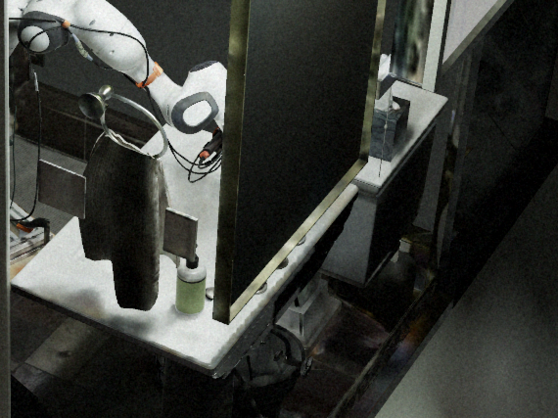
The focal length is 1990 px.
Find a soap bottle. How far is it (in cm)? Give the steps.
Position in the image: (189, 305)
Edge pixels: (176, 287), (205, 288)
Apparent size = √((205 − 176)² + (288 − 287)²) = 29 px
True size ≈ 6.6 cm
Distance from the camera = focal length × true size / apparent size = 1990 × 6.6 / 29 = 452.9 cm
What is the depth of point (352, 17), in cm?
446.6
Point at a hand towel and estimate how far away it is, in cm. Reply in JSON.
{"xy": [123, 237], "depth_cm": 437.2}
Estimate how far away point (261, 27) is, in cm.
399.1
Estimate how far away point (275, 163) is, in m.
4.343
